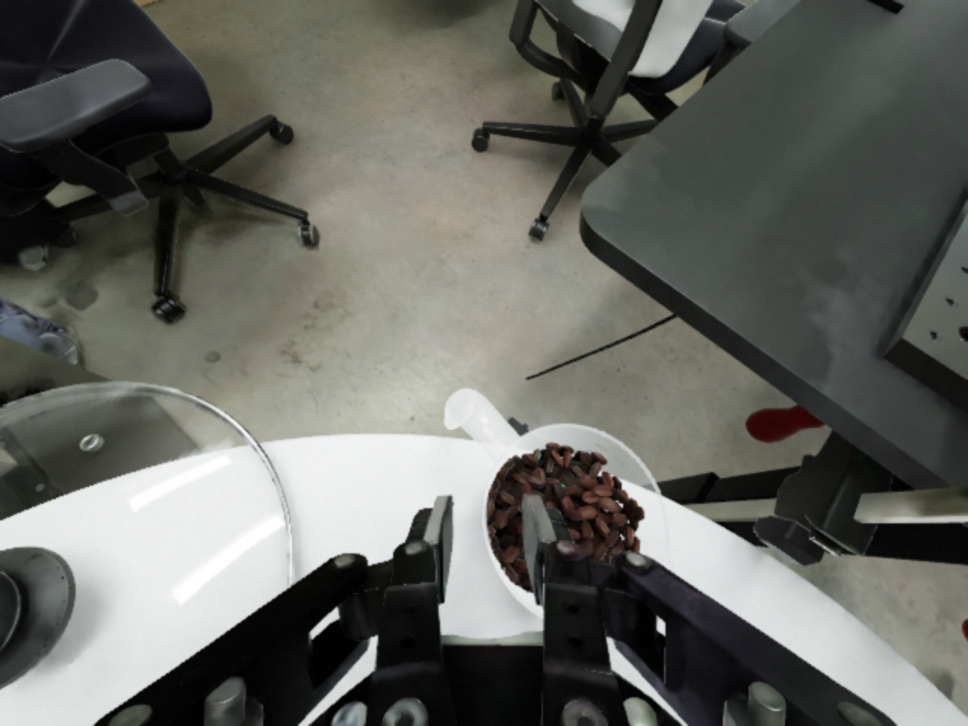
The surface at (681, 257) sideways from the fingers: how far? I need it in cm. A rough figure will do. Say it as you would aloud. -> right by ten centimetres
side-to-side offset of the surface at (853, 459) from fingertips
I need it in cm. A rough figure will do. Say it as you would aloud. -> right by nineteen centimetres
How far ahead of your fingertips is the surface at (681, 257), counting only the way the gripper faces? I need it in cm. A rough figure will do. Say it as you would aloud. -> five centimetres
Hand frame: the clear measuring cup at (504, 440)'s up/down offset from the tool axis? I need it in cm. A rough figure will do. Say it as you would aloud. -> up by three centimetres
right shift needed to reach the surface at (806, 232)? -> yes
